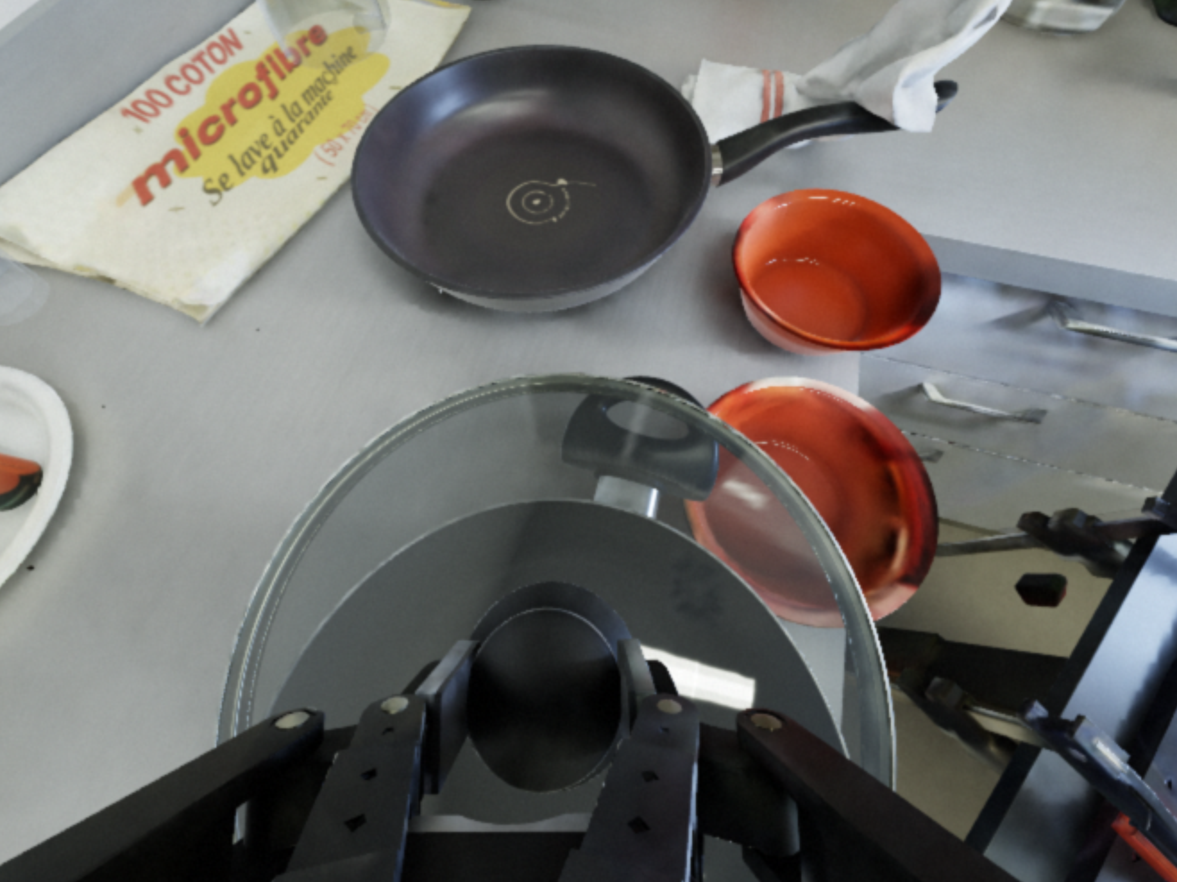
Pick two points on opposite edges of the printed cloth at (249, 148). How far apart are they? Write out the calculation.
Real size ≈ 53.5 cm
Opposite edges: (69, 271), (462, 5)
Apparent size = √((462 - 69)² + (271 - 5)²) = 475 px
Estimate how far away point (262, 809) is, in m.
0.075
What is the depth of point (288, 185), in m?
0.429
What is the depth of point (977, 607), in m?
1.124
